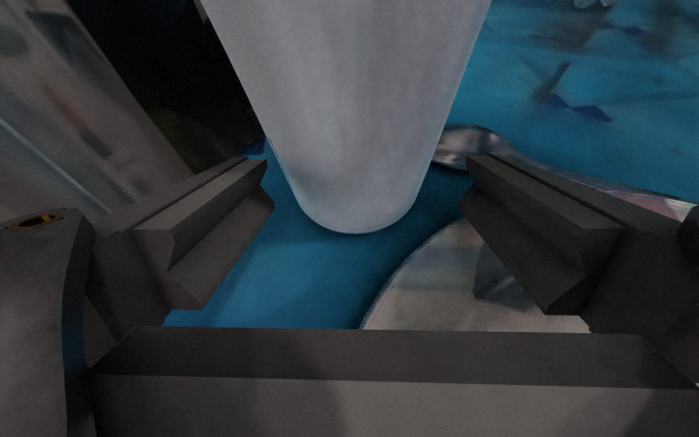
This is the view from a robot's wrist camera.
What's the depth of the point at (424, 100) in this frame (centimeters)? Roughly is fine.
Approximately 7 centimeters.

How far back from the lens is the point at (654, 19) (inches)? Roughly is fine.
It's roughly 10 inches from the lens.

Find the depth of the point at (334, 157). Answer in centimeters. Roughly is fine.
About 8 centimeters from the camera.

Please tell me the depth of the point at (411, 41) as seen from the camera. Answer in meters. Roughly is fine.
It's roughly 0.05 meters from the lens.

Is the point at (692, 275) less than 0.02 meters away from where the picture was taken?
No

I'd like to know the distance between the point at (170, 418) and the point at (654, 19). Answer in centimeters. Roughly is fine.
Around 46 centimeters, point to point.

